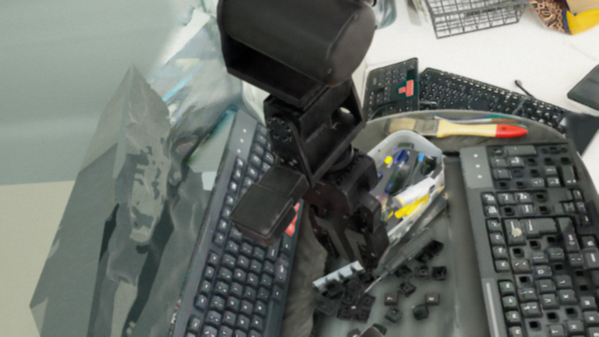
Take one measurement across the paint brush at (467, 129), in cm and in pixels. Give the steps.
Physical size ~ 18.9 cm
Opposite edges: (389, 125), (527, 133)
Size in pixels = sqrt((527 - 389)**2 + (133 - 125)**2) = 138 px
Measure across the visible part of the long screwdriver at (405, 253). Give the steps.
Physical size ~ 11.7 cm
Opposite edges: (362, 293), (431, 230)
Size in pixels = sqrt((431 - 362)**2 + (293 - 230)**2) = 93 px
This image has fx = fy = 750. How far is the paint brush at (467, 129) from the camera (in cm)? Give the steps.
Distance = focal length * physical size / size in pixels = 750 * 18.9 / 138 = 102.7 cm
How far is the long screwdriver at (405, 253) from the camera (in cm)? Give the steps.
Distance = focal length * physical size / size in pixels = 750 * 11.7 / 93 = 94.4 cm
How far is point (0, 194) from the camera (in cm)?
127.2
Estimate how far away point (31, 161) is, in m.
1.180
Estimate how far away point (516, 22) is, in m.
1.869
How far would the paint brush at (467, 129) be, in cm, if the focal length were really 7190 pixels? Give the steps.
Distance = focal length * physical size / size in pixels = 7190 * 18.9 / 138 = 984.7 cm
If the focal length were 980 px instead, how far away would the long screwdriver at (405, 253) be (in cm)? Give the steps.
Distance = focal length * physical size / size in pixels = 980 * 11.7 / 93 = 123.3 cm
